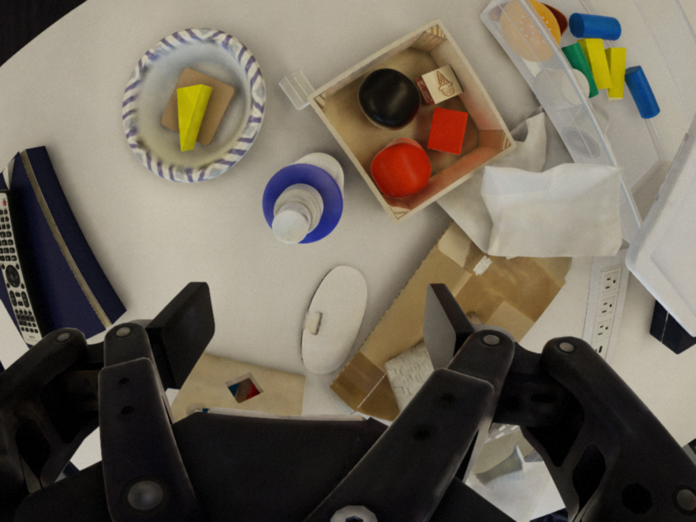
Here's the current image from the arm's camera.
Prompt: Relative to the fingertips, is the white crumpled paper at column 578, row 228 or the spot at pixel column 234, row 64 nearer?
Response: the white crumpled paper at column 578, row 228

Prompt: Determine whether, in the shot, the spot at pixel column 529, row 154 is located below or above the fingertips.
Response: above

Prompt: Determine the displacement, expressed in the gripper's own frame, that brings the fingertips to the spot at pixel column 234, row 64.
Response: 9.5 cm left, 13.8 cm up, 20.6 cm forward

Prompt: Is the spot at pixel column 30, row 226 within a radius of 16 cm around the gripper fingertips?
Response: no

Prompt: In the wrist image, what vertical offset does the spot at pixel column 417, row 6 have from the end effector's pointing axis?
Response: 20.4 cm up

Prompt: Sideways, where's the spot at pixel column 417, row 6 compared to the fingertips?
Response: 8.1 cm right

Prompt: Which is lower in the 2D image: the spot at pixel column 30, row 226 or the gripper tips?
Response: the gripper tips

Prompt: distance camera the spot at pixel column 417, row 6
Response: about 28.2 cm

